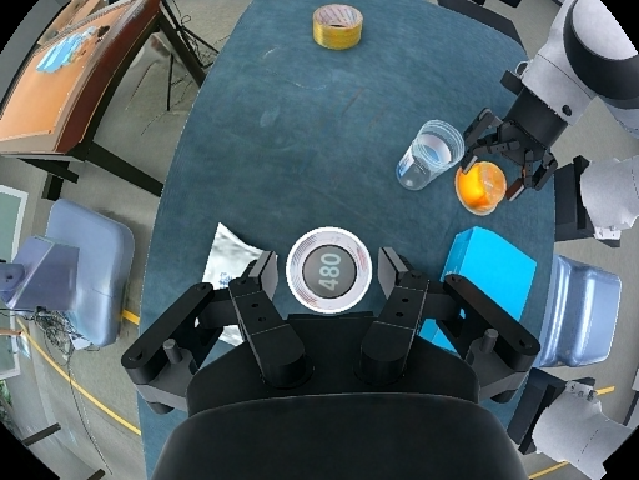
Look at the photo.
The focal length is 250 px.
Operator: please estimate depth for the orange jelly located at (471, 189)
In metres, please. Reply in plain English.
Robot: Measured from the camera, the orange jelly located at (471, 189) is 0.325 m away.
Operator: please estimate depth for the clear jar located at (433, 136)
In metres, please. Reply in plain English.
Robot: Measured from the camera, the clear jar located at (433, 136) is 0.278 m away.
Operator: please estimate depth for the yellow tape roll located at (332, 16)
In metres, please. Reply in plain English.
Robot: Measured from the camera, the yellow tape roll located at (332, 16) is 0.365 m away.
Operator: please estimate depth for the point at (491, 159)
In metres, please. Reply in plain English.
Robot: Measured from the camera, the point at (491, 159) is 0.356 m away.
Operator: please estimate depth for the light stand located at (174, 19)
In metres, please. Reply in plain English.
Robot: Measured from the camera, the light stand located at (174, 19) is 0.755 m away.
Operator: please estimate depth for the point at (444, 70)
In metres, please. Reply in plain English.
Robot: Measured from the camera, the point at (444, 70) is 0.374 m away.
